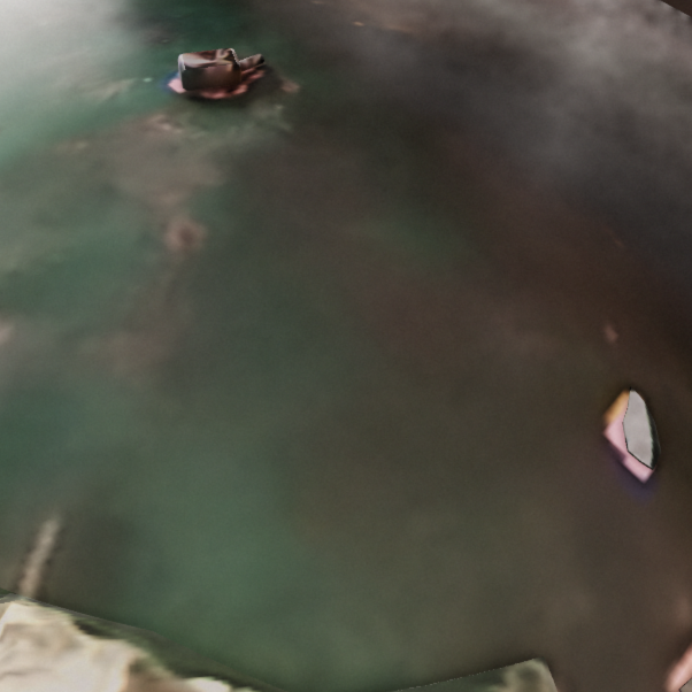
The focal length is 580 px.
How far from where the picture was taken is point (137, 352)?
51.0 centimetres

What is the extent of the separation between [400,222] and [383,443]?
0.272 metres

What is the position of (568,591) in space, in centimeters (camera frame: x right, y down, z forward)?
(17.7, 19.8, 41.8)

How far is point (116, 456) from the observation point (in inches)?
17.70

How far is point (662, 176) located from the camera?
766mm

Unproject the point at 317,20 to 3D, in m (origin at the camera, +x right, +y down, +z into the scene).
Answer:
(-0.048, -0.595, 0.954)

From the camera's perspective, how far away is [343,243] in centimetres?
61.5

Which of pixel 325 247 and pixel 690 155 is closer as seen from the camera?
pixel 325 247

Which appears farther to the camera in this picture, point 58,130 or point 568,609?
point 58,130

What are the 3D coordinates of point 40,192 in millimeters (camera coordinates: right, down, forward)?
(-370, -180, 622)

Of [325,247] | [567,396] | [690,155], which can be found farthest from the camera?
[690,155]

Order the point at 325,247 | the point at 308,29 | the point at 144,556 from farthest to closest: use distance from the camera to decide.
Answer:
the point at 308,29
the point at 325,247
the point at 144,556

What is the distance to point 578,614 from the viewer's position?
0.407 metres

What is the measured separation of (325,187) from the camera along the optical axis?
2.184 ft

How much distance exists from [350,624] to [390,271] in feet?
1.141

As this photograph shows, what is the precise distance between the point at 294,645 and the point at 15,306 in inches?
16.30

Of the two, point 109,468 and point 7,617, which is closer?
point 7,617

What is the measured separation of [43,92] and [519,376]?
0.785 metres

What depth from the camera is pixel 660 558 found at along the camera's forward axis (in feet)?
1.430

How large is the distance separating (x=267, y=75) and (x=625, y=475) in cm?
72.8

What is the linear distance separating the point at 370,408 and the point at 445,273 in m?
0.184

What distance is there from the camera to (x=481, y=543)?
43.9cm

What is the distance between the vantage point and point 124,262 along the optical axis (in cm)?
57.1
